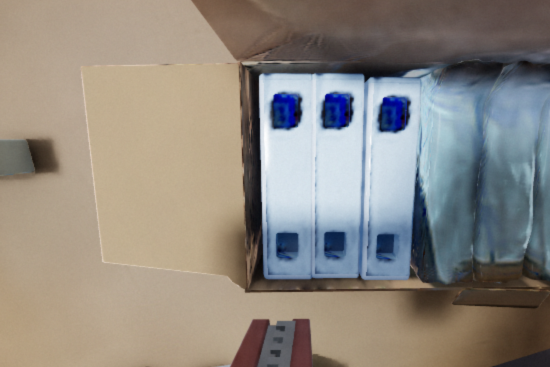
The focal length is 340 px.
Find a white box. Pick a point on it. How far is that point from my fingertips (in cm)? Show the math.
Where the fingertips would meet: pixel (281, 359), depth ≈ 7.5 cm
White box: pixel (293, 262), depth ≈ 14.4 cm
Ahead = object depth - fingertip depth = 14.4 - 7.5 = 6.9 cm
Right of the fingertips ≈ -0.3 cm
Down from the fingertips ≈ -0.9 cm
Distance = sqrt(ahead^2 + right^2 + down^2) = sqrt(6.9^2 + (-0.3)^2 + (-0.9)^2) = 7.0 cm
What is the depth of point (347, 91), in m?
0.133
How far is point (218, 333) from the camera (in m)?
0.245
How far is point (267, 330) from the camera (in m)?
0.071
